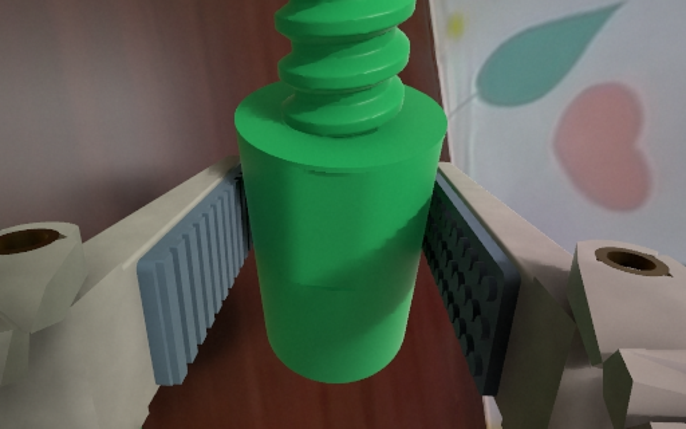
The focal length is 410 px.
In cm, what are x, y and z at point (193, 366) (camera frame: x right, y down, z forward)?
(-6.9, 7.0, 18.8)

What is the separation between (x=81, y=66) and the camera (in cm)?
16.3

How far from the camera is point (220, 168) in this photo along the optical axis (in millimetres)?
87

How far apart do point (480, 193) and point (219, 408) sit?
176mm

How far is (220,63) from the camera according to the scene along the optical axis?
0.20 metres

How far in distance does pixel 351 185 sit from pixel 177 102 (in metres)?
0.15

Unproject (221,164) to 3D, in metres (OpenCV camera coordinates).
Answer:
(-0.027, -0.011, 0.090)

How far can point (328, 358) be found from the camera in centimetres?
10.0

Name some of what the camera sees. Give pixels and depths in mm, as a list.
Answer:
- green column (340, 228): 75 mm

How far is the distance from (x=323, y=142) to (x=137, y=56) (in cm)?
14.6

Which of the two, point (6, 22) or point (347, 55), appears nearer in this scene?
point (347, 55)

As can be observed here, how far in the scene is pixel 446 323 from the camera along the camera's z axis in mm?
307

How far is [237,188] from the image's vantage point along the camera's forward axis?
8.2 cm

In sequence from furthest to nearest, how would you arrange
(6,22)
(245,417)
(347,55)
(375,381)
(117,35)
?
(375,381) > (245,417) > (117,35) > (6,22) > (347,55)

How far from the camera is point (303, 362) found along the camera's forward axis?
10.4cm

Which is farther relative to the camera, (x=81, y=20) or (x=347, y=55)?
(x=81, y=20)

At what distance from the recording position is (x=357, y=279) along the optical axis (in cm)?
8.3

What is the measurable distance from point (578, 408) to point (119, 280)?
0.05 m
